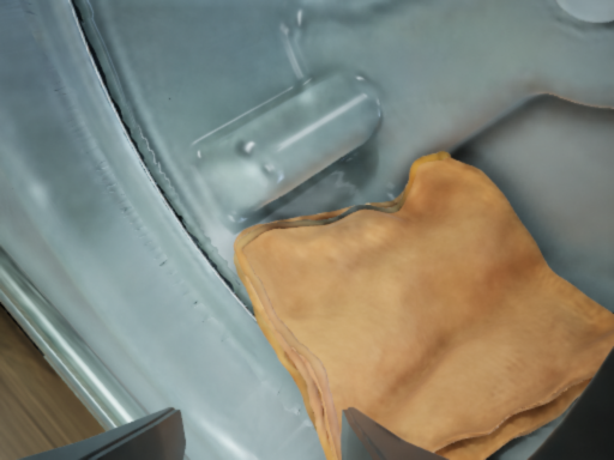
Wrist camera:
<question>How far must the fingertips go to be at the point at x=560, y=242?</question>
<answer>130 mm</answer>
<question>Quick sanity check: is the point at x=121, y=126 closer than 200 mm to the end effector tips?</question>
<answer>yes</answer>
<question>How much more forward travel do the fingers need to be level with the point at x=206, y=97?</question>
<answer>110 mm</answer>
<question>do i go right to grab the point at x=206, y=97?</question>
<answer>no</answer>
